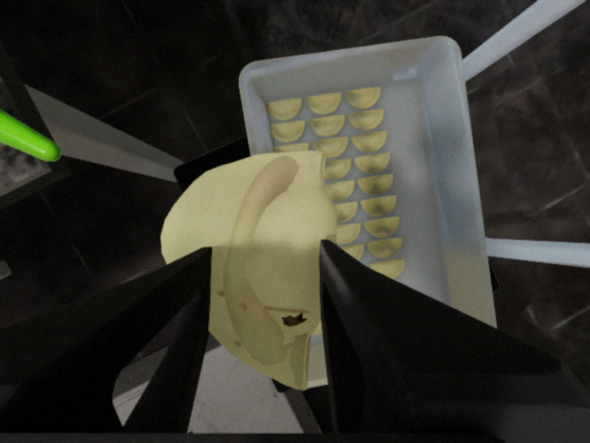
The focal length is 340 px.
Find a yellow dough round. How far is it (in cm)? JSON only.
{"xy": [259, 197], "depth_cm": 11.2}
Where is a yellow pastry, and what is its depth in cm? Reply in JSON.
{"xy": [384, 229], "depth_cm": 45.6}
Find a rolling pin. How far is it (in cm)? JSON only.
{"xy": [15, 137], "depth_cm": 14.7}
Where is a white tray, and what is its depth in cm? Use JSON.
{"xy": [440, 268], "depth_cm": 47.7}
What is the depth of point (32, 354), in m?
0.043
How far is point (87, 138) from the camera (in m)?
0.352
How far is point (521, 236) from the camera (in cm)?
92.8
